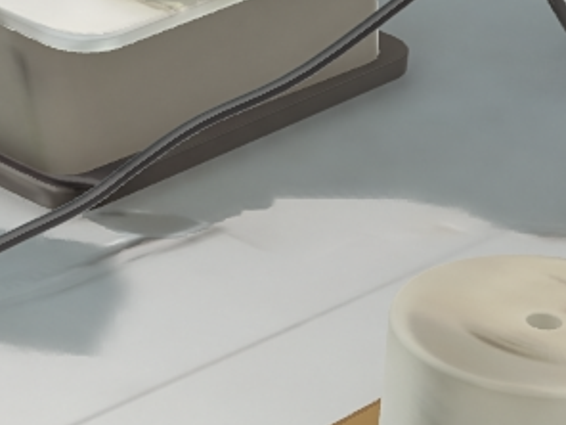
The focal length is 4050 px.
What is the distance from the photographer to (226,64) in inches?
53.44

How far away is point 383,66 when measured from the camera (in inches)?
55.78

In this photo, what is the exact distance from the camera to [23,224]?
1.26m

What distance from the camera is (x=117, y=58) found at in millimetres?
1316

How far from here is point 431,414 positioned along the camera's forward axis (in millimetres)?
1131

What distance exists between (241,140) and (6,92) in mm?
95

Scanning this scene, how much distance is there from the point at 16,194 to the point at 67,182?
0.02m

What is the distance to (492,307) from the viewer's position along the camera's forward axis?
3.798 ft

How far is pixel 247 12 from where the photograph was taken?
1358 mm

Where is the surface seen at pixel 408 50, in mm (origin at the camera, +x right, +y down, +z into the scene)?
(44, -57, 1431)

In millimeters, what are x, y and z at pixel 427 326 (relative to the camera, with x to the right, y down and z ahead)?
(41, 32, 1144)

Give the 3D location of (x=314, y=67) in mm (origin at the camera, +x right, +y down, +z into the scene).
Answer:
(10, -48, 1338)

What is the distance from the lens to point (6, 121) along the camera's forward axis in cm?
131.7

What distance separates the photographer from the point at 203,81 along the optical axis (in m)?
1.35

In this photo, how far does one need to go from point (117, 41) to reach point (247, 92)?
69 millimetres
